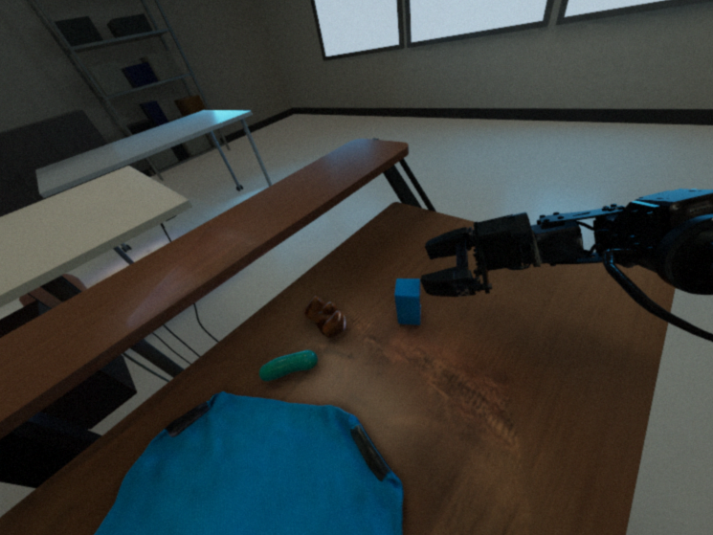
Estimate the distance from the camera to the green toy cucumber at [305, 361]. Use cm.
33.0 cm
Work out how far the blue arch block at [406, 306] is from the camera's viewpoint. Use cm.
34.2 cm
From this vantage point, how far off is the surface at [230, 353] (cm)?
38.6 cm
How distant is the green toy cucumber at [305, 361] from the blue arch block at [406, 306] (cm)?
14.2 cm
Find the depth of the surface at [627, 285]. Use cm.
16.9 cm
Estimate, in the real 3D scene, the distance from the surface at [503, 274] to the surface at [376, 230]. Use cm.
24.3 cm
